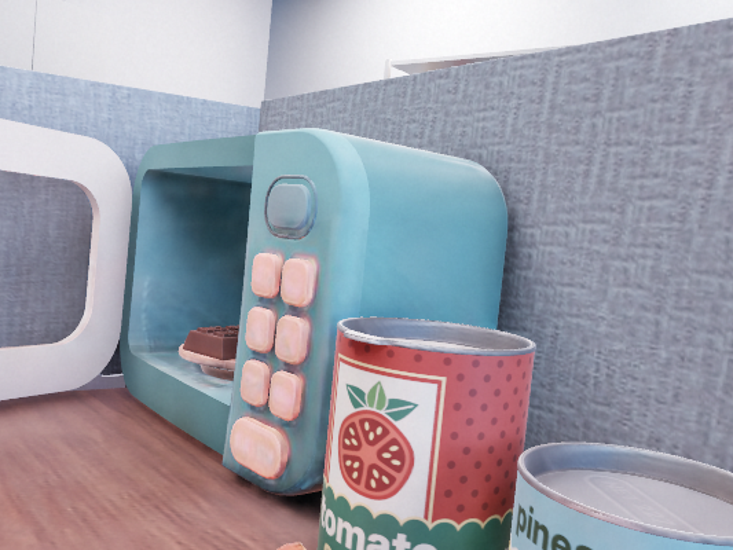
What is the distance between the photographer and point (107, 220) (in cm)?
42.2

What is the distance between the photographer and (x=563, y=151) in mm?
304

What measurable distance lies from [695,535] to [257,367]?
0.591 ft

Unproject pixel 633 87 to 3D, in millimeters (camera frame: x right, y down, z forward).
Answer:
(104, -73, 280)

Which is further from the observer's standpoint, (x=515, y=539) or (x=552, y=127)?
(x=552, y=127)

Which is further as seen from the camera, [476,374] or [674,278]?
[674,278]

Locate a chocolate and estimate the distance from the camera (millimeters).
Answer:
[222, 338], 368 millimeters

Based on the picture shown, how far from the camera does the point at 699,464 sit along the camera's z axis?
20.2 cm

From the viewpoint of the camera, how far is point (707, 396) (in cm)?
25.4

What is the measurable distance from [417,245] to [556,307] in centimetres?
6.9

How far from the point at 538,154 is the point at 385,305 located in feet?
0.335

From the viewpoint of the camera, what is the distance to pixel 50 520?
24.9 cm

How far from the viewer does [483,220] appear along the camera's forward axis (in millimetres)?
310

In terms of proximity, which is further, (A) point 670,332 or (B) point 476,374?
(A) point 670,332

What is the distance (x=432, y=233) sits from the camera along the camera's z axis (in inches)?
11.35

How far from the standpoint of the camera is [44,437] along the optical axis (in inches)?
13.23

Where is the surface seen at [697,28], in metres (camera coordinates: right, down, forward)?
(0.120, -0.090, 0.261)

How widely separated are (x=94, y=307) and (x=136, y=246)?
4.4 cm
